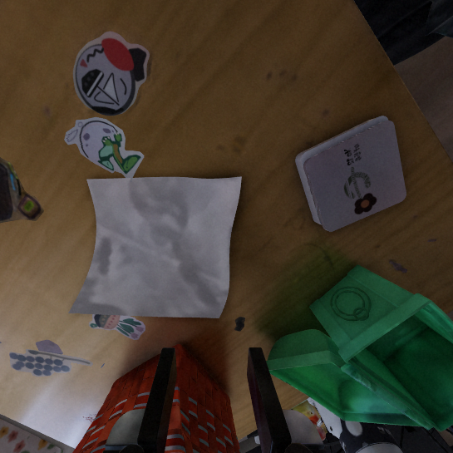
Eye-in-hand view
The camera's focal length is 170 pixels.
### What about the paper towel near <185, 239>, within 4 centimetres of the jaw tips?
no

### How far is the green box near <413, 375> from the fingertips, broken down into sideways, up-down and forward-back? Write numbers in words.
twenty-two centimetres to the right, ten centimetres down, seven centimetres forward

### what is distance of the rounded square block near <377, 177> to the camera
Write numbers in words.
fourteen centimetres

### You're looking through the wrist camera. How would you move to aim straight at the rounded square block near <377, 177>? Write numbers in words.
fourteen centimetres to the right, ten centimetres up

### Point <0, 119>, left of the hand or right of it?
left

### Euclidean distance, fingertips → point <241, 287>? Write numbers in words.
ten centimetres

